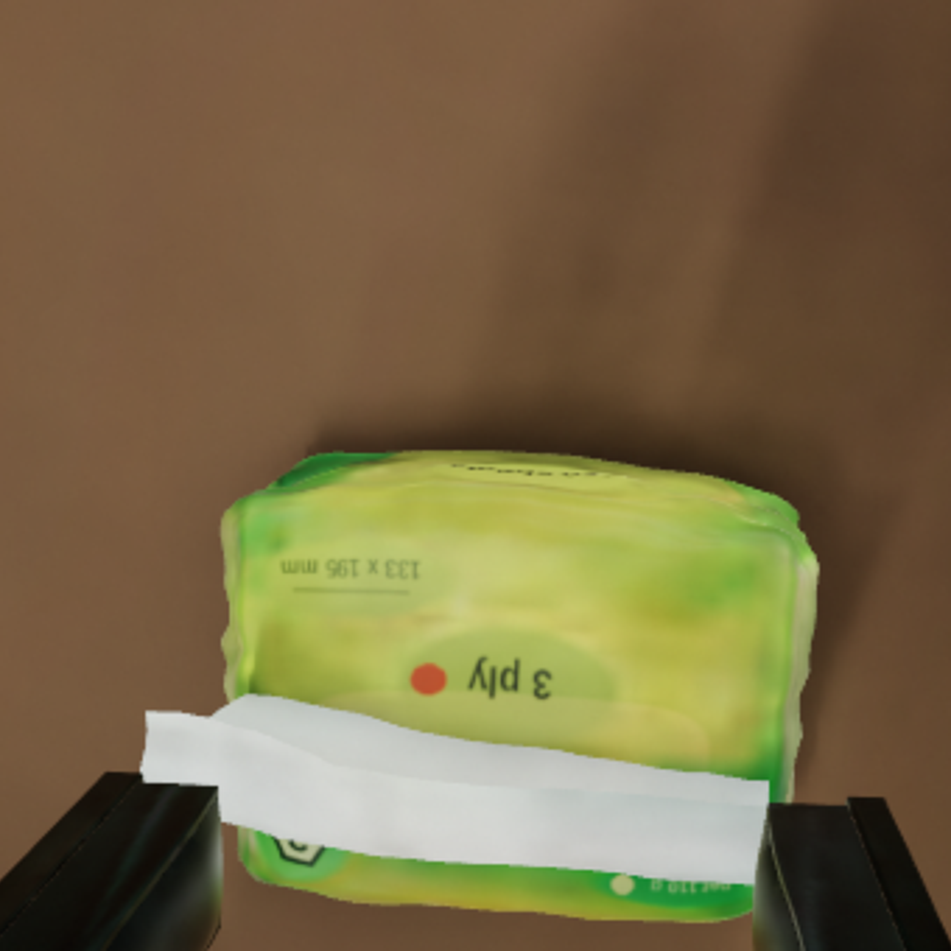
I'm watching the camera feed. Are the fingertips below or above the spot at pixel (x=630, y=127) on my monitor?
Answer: below
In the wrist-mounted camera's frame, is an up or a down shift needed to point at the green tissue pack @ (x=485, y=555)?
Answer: up
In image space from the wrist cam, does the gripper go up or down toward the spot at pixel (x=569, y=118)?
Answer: up
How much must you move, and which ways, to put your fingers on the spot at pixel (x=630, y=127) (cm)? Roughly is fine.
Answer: right 2cm, up 11cm, forward 16cm
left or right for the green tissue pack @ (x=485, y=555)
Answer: left
